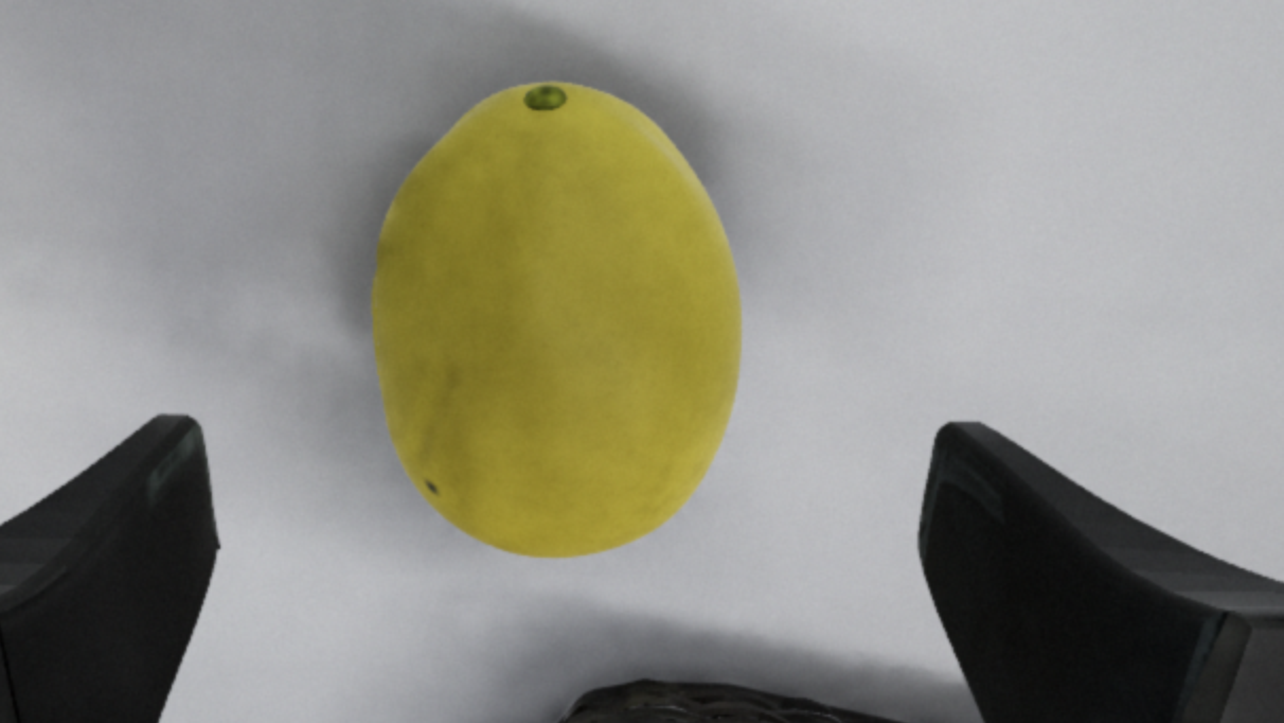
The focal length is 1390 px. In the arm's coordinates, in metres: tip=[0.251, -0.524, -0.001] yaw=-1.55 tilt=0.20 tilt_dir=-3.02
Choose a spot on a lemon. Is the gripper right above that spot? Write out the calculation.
Lemon: pixel (537, 321)
Going straight down, the gripper lands at: (559, 405)
Error right in the image: about -0.004 m
Error up in the image: about 0.013 m
Image right, in the arm's axes = (cos(yaw), sin(yaw)) = (cos(-1.55), sin(-1.55)) = (0.021, -1.000)
Image up, in the arm's axes = (-sin(yaw), cos(yaw)) = (1.000, 0.021)
Move = error right * image right + error up * image up = -0.004 * (0.021, -1.000) + 0.013 * (1.000, 0.021) = (0.013, 0.004) m
Goal = tip + move = (0.251, -0.524) + (0.013, 0.004) = (0.264, -0.520) m
Distance to move = sqrt(0.013^2 + 0.004^2) = 0.014 m
Lined up (within 0.02 m)? 0.014 < 0.02, so yes
